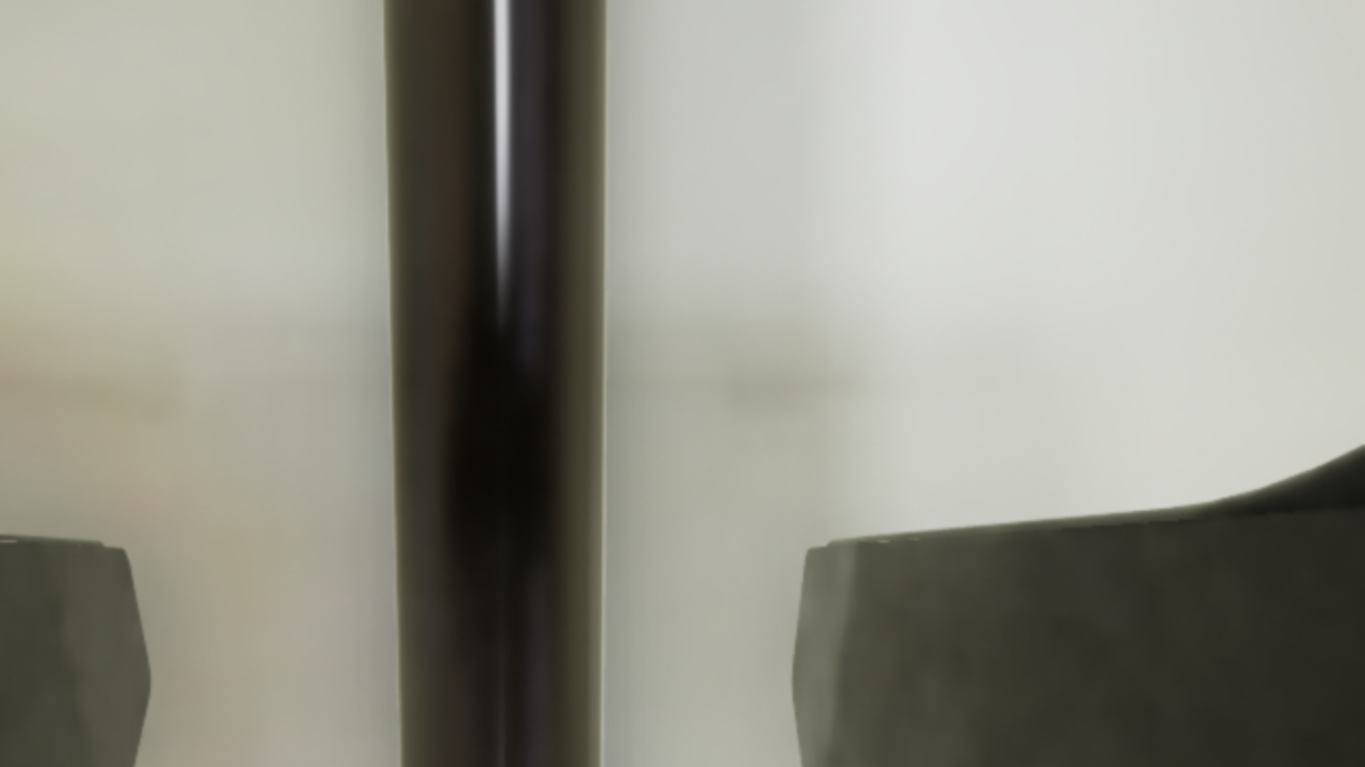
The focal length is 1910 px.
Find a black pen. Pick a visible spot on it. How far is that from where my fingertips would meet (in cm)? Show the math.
Where the fingertips would meet: pixel (468, 608), depth ≈ 11.7 cm
Black pen: pixel (486, 420), depth ≈ 12.5 cm
Forward = object depth − fingertip depth = 12.5 − 11.7 = 0.8 cm
Right of the fingertips ≈ 0.1 cm
Down from the fingertips ≈ -1.2 cm
Total distance = √(forward² + right² + down²) = √(0.8² + 0.1² + (-1.2)²) = 1.4 cm
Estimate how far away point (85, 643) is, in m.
0.10
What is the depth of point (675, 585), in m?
0.14
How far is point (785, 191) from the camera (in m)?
0.14
